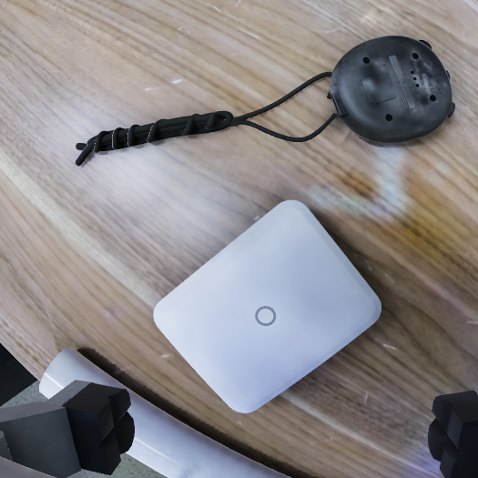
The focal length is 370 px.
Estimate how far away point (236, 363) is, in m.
0.177
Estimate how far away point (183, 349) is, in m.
0.176
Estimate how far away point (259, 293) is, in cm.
17.6
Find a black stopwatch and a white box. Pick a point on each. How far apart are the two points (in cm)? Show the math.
Black stopwatch: at (364, 96), depth ≈ 18.4 cm
White box: at (272, 312), depth ≈ 17.7 cm
Gap across the image ≈ 12.0 cm
Depth gap = 18.4 - 17.7 = 0.7 cm
Straight-line distance = √(gap across the image² + depth gap²) = √(12.0² + 0.7²) = 12.0 cm
